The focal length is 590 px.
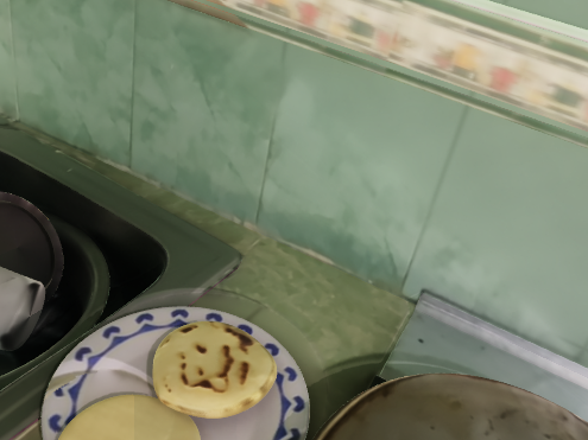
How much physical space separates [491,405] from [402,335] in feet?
0.438

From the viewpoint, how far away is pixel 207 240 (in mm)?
709

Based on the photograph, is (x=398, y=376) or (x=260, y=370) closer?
(x=260, y=370)

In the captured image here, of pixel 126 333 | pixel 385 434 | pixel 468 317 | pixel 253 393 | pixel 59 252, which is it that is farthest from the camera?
pixel 59 252

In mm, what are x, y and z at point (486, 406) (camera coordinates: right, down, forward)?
(168, 162, 507)

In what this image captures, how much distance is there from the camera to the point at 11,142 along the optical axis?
812 millimetres

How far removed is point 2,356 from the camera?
27.62 inches

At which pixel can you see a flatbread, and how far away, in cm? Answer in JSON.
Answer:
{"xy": [200, 350], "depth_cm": 53.3}

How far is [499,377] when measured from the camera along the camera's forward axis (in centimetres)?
59.5

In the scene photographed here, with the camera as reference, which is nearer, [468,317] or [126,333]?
[126,333]

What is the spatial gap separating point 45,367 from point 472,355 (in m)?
0.414

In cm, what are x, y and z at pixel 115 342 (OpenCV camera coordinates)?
(-16.2, 11.1, 54.7)

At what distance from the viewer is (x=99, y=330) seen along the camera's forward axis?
55.0cm

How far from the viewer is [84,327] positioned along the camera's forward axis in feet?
2.080

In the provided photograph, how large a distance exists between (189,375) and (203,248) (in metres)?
0.213

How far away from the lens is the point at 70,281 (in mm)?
772

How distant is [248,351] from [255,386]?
0.129 feet

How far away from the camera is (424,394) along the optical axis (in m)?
0.507
